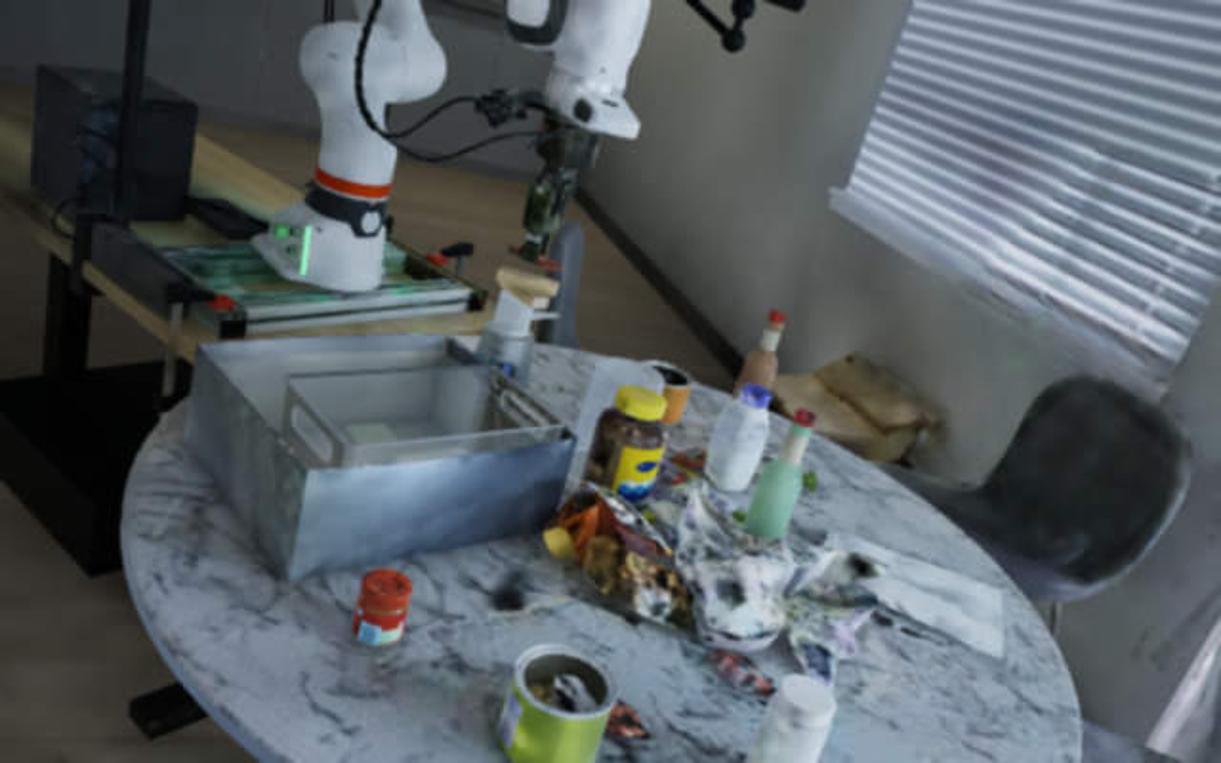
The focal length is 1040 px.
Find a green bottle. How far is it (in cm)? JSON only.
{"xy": [783, 475], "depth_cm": 118.0}
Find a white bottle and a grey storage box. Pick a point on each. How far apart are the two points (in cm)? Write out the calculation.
White bottle: at (745, 422), depth ~ 130.7 cm
Grey storage box: at (319, 529), depth ~ 93.1 cm
Gap in the image plane ~ 43.7 cm
Depth gap = 130.7 - 93.1 = 37.6 cm
Distance = sqrt(gap in the image plane**2 + depth gap**2) = sqrt(43.7**2 + 37.6**2) = 57.6 cm
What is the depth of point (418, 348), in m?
1.252
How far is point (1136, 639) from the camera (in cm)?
219.2
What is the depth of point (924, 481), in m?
2.328
